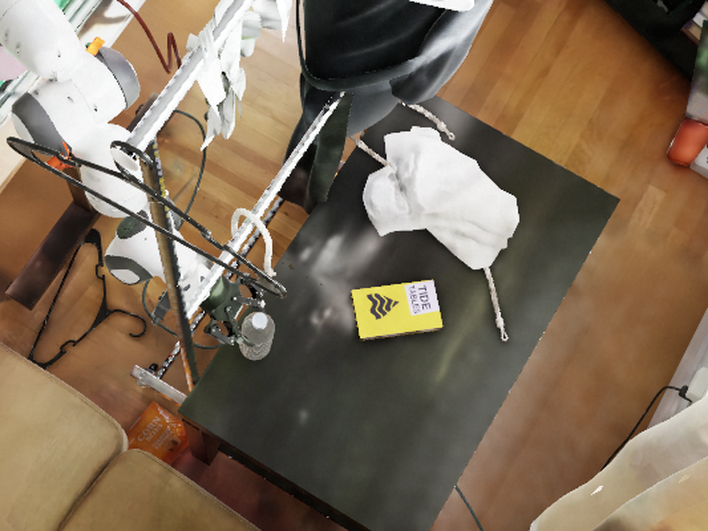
Q: Which has the larger depth value, the black plastic hanger located at (17, 144) or the white cloth located at (424, 189)? Return JSON.
A: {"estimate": "white cloth"}
Q: Which has the larger depth value, the spot at (209, 43) or the yellow book located at (377, 316)? Return JSON.
A: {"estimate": "yellow book located at (377, 316)"}
Q: Which has the larger depth value, the spot at (250, 118) or the spot at (218, 402)? Return JSON.
A: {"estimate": "spot at (250, 118)"}
Q: Which has the larger depth value, the spot at (25, 494) or the metal clothes stand located at (157, 375)? Return JSON.
A: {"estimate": "metal clothes stand located at (157, 375)"}
Q: If I'm looking through this camera, how far away is the spot at (55, 467) (m)? Return JSON.
A: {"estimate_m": 2.42}
Q: Give me the range from the camera to the spot at (199, 409). Report lengths in m. Return JSON.
A: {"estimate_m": 2.48}
